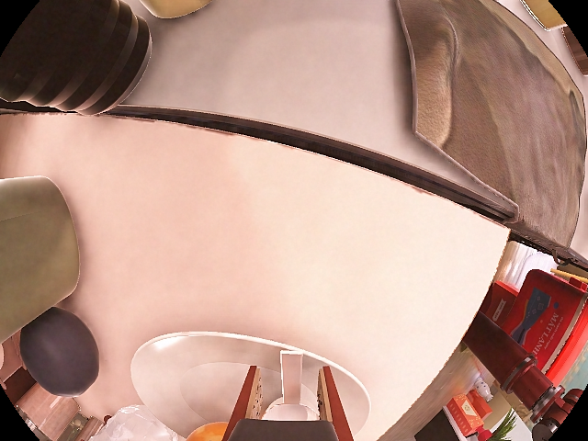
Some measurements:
Depth-wise, the spot at pixel (x=107, y=68) or the mottled cloth near (x=515, y=111): which comes first?
Answer:
The spot at pixel (x=107, y=68)
How far is the dark oval ball near (x=60, y=340) from me, looking through this camera, in centimeters? Roughly is fine.
Answer:
9 cm
How much more distant than the spot at pixel (x=527, y=292) is the spot at pixel (x=453, y=372), in centimeters? Roughly is fine.
Answer:
51 cm
